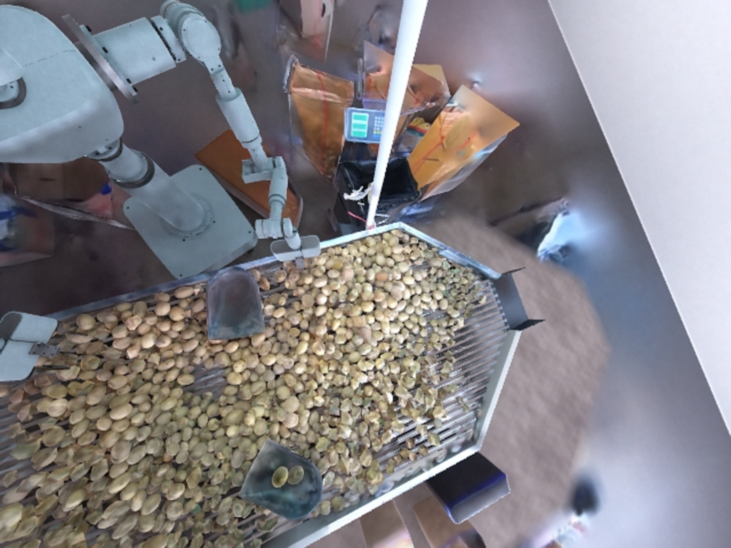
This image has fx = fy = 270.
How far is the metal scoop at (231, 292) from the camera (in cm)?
96.6
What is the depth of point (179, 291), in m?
0.94
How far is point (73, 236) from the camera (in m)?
1.69
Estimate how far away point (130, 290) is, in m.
1.71
